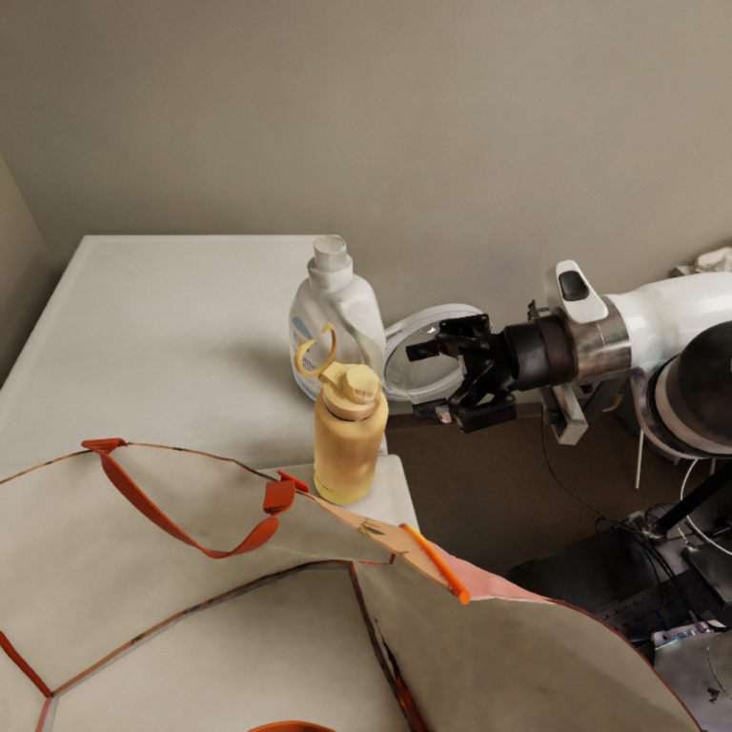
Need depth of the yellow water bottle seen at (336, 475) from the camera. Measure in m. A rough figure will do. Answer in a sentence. That's 0.58 m.
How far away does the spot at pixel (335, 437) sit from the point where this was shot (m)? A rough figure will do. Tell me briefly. Roughly 0.51 m.
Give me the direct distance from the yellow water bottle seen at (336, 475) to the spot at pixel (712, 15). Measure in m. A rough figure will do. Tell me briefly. Looks like 1.47 m.
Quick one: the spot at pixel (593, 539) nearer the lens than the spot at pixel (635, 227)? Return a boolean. True
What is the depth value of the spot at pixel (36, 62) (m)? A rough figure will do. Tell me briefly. About 0.94 m from the camera.
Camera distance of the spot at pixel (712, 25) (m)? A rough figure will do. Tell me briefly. Looks like 1.11 m.
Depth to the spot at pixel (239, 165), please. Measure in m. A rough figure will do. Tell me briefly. Looks like 1.16 m.
